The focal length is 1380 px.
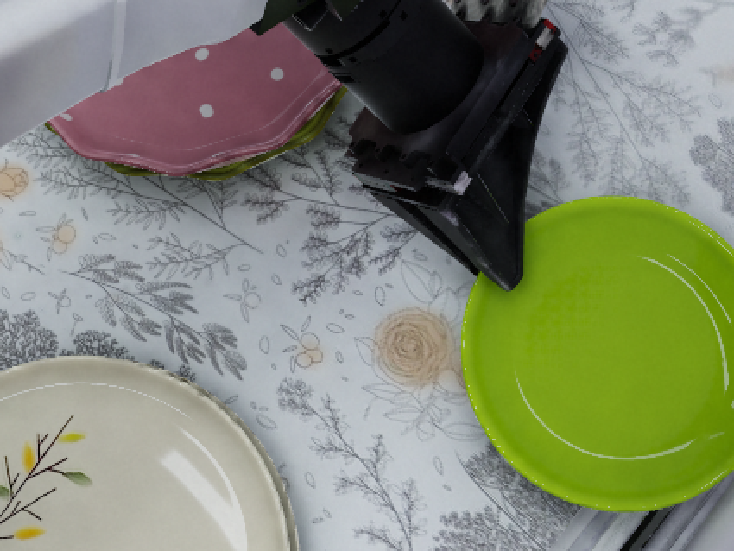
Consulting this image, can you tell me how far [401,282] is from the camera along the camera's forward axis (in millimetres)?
700

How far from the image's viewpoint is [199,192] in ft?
2.372

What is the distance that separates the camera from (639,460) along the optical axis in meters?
0.659

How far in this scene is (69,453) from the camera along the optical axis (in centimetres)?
67.2

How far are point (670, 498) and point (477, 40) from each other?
0.752ft

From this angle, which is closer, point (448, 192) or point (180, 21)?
point (180, 21)

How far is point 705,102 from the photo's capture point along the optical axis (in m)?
0.711

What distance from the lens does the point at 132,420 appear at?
2.216 ft

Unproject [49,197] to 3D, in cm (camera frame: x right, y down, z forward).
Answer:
(-16.8, -4.1, 73.0)

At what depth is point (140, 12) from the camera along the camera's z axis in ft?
1.443

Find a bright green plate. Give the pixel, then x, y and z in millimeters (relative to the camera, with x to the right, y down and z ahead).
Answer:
(658, 346), at (142, 34, 671)

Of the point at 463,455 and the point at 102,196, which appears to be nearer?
the point at 463,455

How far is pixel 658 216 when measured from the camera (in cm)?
67.3

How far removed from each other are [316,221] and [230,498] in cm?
14.8

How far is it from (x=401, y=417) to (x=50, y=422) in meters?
0.172

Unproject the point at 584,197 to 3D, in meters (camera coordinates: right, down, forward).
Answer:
(0.111, -0.040, 0.703)

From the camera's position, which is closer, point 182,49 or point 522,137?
point 182,49

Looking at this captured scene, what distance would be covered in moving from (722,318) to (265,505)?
0.239m
